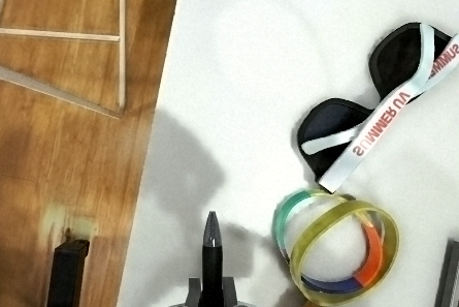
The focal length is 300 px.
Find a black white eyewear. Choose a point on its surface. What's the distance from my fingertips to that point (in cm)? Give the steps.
Where the fingertips would meet: at (212, 296), depth ≈ 17.6 cm
Black white eyewear: at (320, 143), depth ≈ 19.7 cm
Forward = object depth - fingertip depth = 19.7 - 17.6 = 2.1 cm
Right of the fingertips ≈ 7.0 cm
Down from the fingertips ≈ -8.7 cm
Straight-line distance = sqrt(forward^2 + right^2 + down^2) = sqrt(2.1^2 + 7.0^2 + (-8.7)^2) = 11.4 cm
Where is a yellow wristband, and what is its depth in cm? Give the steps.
Pixel: (308, 233)
Edges: (304, 295), (386, 212)
Apparent span = sqrt((386 - 304)^2 + (295 - 212)^2) = 117 px
Physical span ≈ 7.3 cm
Distance = focal length * physical span / apparent span = 300 * 7.3 / 117 = 18.7 cm
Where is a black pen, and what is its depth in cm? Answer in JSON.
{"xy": [208, 293], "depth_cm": 16.3}
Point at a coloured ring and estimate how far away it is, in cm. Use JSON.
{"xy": [352, 286], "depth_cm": 19.7}
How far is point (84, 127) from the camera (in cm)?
95.6
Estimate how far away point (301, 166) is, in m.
0.216
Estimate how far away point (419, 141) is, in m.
0.217
